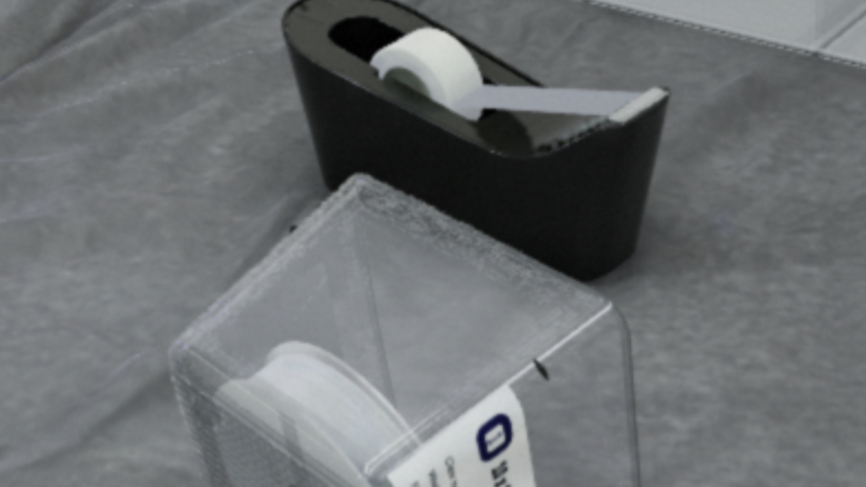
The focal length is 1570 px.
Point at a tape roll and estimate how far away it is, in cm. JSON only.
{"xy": [446, 83], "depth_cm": 56.2}
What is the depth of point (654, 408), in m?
0.486
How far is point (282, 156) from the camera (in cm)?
64.8
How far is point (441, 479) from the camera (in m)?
0.355
